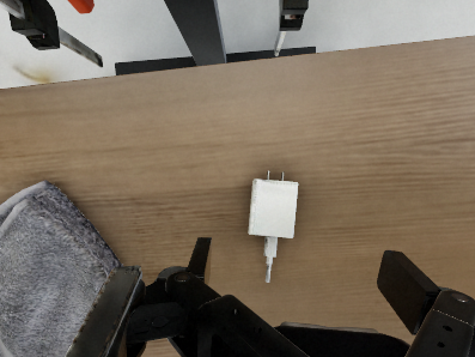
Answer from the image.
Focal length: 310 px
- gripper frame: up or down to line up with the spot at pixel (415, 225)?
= down
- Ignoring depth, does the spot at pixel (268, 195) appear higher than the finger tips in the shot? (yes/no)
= yes
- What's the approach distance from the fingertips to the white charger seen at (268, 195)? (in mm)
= 95
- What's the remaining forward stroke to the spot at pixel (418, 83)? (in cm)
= 13.4
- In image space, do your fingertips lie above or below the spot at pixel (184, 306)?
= above
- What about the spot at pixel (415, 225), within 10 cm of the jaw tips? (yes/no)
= no
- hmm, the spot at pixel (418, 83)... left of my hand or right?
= right
